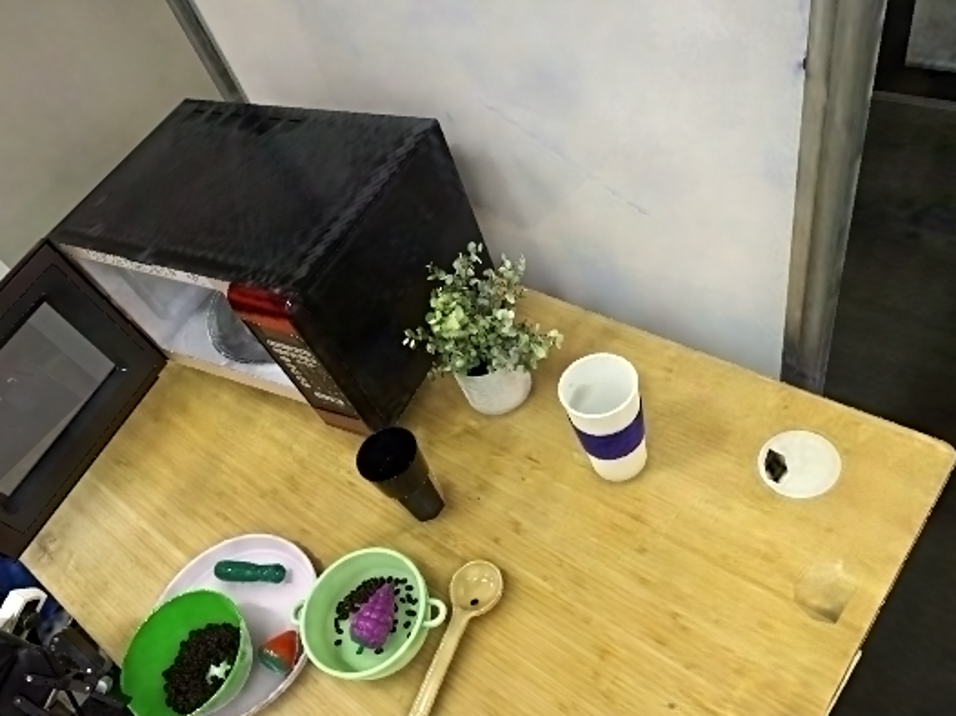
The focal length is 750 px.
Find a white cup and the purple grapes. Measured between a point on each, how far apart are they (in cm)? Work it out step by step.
White cup: at (598, 380), depth ≈ 88.0 cm
Purple grapes: at (371, 622), depth ≈ 86.5 cm
Offset across the image ≈ 38.3 cm
Depth offset = 88.0 - 86.5 = 1.5 cm
Straight-line distance = √(offset across the image² + depth offset²) = √(38.3² + 1.5²) = 38.3 cm
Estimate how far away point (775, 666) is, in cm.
77.2
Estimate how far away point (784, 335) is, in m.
0.97
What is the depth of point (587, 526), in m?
0.91
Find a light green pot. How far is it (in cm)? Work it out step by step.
Pixel: (322, 631)
Edges: (316, 666), (416, 567)
Apparent span = √((416 - 316)² + (666 - 567)²) = 141 px
Real span ≈ 15.4 cm
Depth = focal length · real span / apparent span = 750 · 15.4 / 141 = 81.9 cm
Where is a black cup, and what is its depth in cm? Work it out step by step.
Pixel: (417, 497)
Edges: (383, 495), (425, 454)
Apparent span = √((425 - 383)² + (495 - 454)²) = 59 px
Real span ≈ 7.0 cm
Depth = focal length · real span / apparent span = 750 · 7.0 / 59 = 89.0 cm
